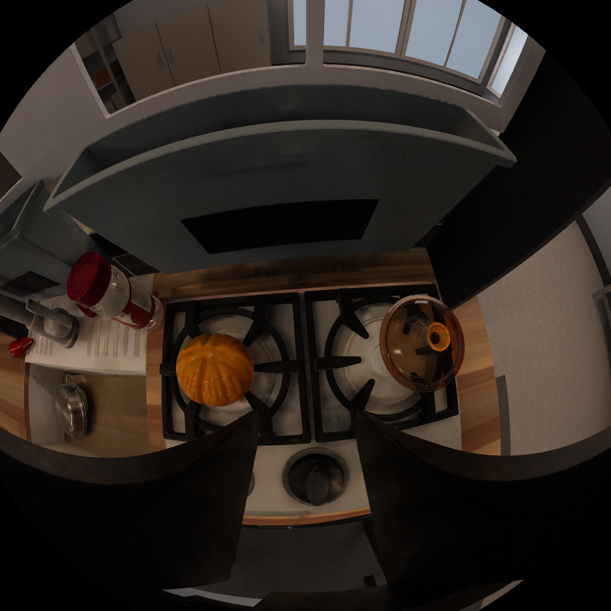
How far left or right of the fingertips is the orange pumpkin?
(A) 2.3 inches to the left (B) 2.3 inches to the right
A
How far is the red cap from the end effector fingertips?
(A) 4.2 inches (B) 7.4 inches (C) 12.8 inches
B
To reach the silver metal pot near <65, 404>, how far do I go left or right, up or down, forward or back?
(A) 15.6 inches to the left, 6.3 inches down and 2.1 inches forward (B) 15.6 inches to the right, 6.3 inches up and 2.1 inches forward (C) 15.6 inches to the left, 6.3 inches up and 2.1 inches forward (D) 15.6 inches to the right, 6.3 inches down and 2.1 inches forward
A
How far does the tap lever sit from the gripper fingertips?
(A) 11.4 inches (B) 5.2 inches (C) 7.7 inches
A
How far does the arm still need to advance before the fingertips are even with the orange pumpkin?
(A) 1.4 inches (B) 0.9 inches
A
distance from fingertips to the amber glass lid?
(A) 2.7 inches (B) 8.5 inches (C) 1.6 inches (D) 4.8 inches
D
